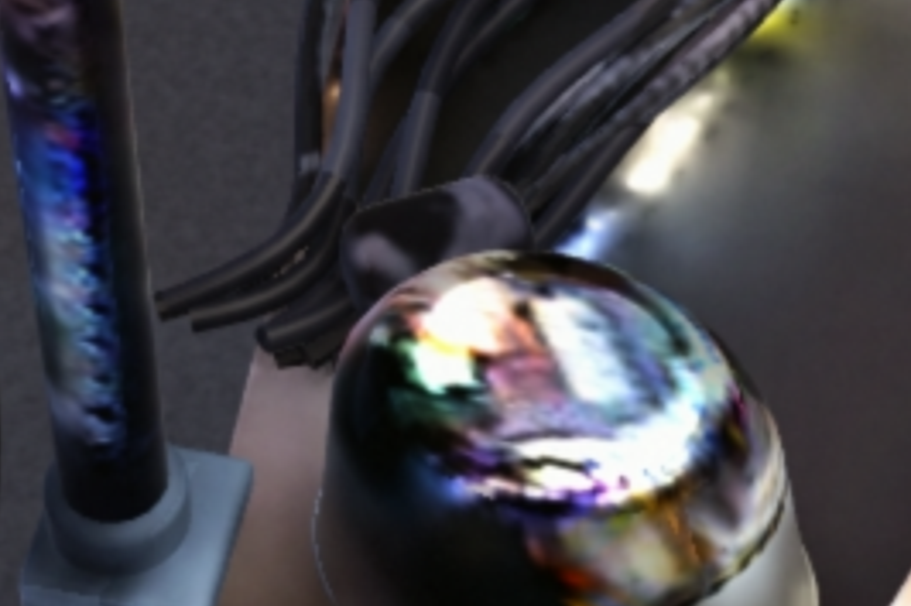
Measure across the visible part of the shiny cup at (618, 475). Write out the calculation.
Physical span: about 8.0 cm
Edges: (321, 475), (786, 475)
Span in pixels = 786 - 321 = 465 px
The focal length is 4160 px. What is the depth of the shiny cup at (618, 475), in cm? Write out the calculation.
Depth = focal length * physical span / span in pixels = 4160 * 8.0 / 465 = 71.6 cm
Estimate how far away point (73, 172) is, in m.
0.634
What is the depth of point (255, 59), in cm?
185.7
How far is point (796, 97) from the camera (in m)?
0.810
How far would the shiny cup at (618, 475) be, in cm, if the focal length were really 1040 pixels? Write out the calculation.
Depth = focal length * physical span / span in pixels = 1040 * 8.0 / 465 = 17.9 cm
